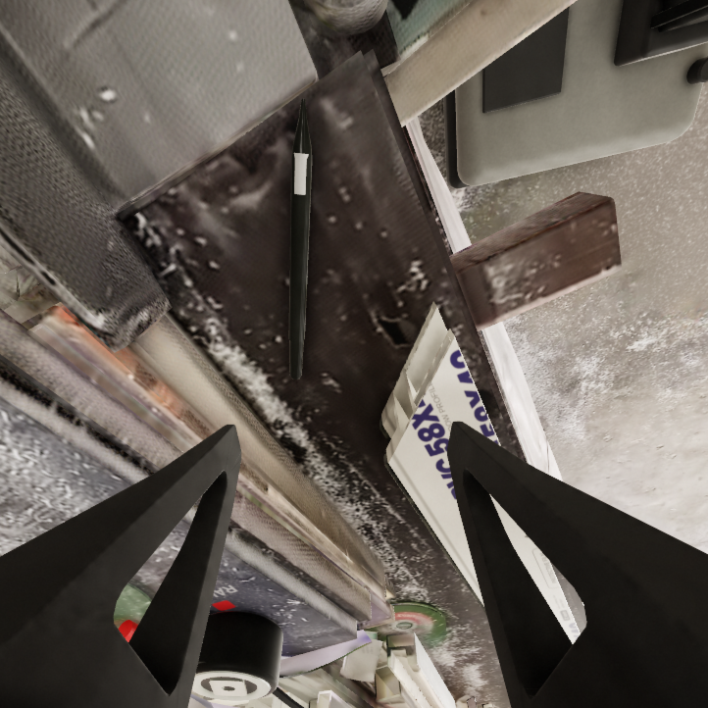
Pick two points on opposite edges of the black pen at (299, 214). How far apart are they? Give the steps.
Physical size ≈ 12.7 cm
Edge pixels: (297, 379), (302, 99)
Apparent size = √((302 − 297)² + (379 − 99)²) = 280 px
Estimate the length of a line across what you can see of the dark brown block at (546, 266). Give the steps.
Physical size ≈ 4.9 cm
Edge pixels: (525, 217), (559, 297)
Apparent size = √((559 − 525)² + (297 − 217)²) = 87 px
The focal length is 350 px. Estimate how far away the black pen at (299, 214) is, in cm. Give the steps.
Depth = focal length × physical size ÷ apparent size = 350 × 12.7 ÷ 280 = 15.9 cm
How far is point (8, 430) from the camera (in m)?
0.137
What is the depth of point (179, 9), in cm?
12.6
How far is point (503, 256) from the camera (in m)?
0.183
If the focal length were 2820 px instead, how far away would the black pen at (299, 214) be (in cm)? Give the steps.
Depth = focal length × physical size ÷ apparent size = 2820 × 12.7 ÷ 280 = 127.9 cm
